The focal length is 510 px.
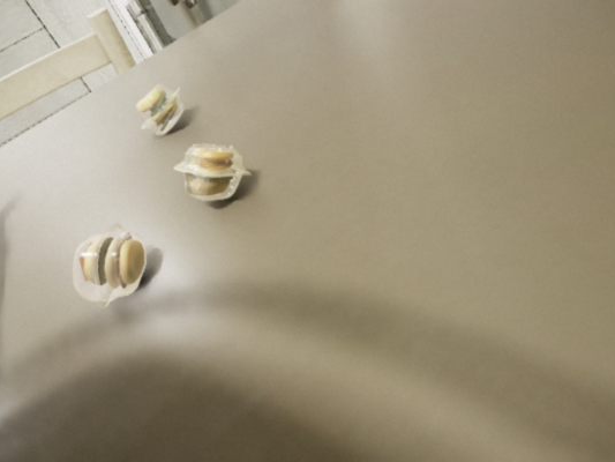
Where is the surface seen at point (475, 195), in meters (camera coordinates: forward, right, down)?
(0.246, 0.082, -0.017)

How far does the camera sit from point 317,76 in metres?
0.411

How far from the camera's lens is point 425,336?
0.200 m

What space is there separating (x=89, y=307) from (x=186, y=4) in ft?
2.956

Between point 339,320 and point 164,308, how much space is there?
0.101 m

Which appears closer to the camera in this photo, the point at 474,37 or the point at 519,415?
the point at 519,415

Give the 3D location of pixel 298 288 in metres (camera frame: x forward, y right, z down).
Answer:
(0.246, -0.004, 0.027)

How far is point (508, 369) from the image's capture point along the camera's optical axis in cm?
17.8

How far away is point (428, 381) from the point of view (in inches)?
7.32

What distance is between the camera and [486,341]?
0.619 feet

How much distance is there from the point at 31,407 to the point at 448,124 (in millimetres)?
265

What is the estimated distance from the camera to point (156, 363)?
0.804 feet

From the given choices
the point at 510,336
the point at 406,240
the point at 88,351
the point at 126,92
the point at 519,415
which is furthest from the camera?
the point at 126,92

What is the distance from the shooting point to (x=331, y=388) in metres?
0.199

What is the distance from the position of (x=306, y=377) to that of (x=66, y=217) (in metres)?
0.264

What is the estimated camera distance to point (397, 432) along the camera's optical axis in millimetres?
177

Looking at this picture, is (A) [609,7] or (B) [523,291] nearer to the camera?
(B) [523,291]
